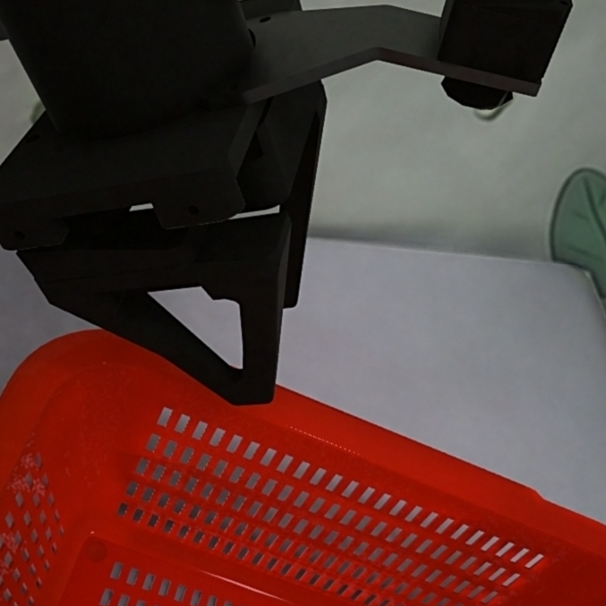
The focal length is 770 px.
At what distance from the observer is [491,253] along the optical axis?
575 mm

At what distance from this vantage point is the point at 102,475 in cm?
31.6

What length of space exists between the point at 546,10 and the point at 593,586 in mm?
239

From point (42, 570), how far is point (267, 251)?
0.192 metres

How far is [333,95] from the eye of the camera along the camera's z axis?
394mm

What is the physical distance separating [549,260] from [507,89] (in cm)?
40.7

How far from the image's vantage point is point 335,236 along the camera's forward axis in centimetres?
50.3

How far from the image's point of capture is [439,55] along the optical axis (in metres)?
0.179

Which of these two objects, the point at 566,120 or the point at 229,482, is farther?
the point at 566,120

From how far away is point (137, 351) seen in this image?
278 millimetres

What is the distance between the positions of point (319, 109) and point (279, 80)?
59 mm

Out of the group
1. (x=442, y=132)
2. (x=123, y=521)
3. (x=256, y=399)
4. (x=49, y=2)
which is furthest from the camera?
(x=442, y=132)

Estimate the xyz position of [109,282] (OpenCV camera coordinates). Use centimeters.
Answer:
(-4.9, -0.5, 19.6)

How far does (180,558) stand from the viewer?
342 mm

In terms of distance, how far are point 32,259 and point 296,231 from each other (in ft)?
0.310

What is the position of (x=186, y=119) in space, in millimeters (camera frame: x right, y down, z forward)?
(-28, -43, 185)

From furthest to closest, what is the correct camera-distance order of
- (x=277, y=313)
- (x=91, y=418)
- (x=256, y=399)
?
(x=91, y=418) → (x=256, y=399) → (x=277, y=313)

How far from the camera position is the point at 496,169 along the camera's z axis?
1.629 feet

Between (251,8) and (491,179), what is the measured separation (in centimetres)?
30.4

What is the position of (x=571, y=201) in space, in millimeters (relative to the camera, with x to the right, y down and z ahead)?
(181, -68, 522)

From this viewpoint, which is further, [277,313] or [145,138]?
[277,313]

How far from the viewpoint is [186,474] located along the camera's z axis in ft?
1.014

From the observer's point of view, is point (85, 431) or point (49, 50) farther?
point (85, 431)
